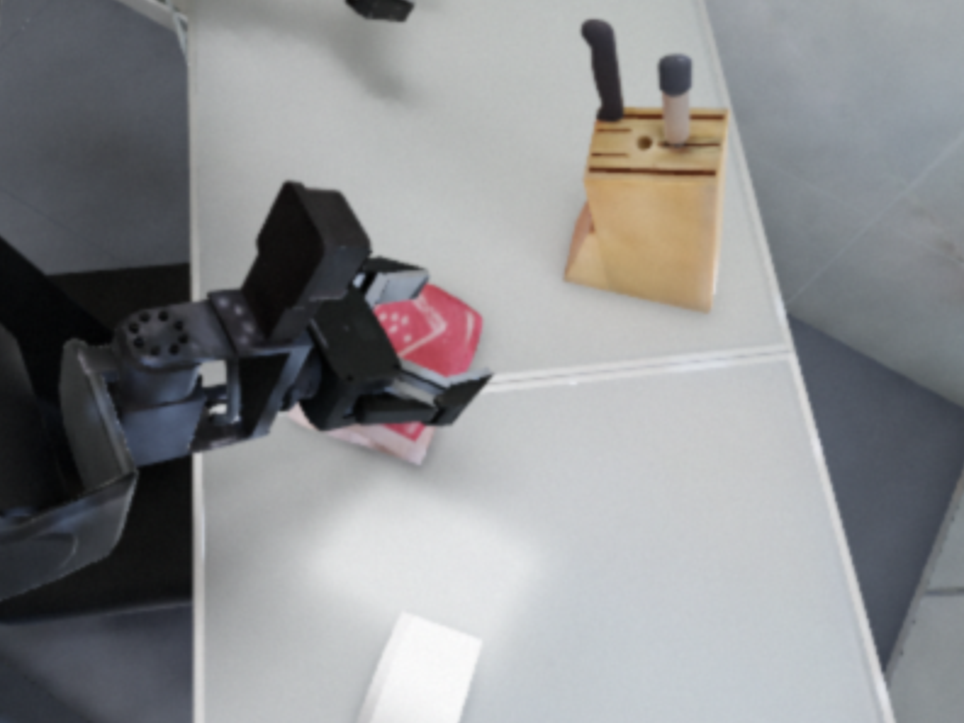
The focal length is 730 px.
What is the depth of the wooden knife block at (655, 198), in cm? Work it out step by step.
Actual size ~ 11.3 cm
Opposite edges: (584, 185), (722, 212)
Size in the image = sqrt((722 - 584)**2 + (212 - 185)**2) = 141 px
Distance = focal length * actual size / size in the image = 730 * 11.3 / 141 = 58.5 cm
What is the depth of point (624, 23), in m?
0.863
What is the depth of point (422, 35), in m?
0.839
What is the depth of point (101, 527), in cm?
33.3
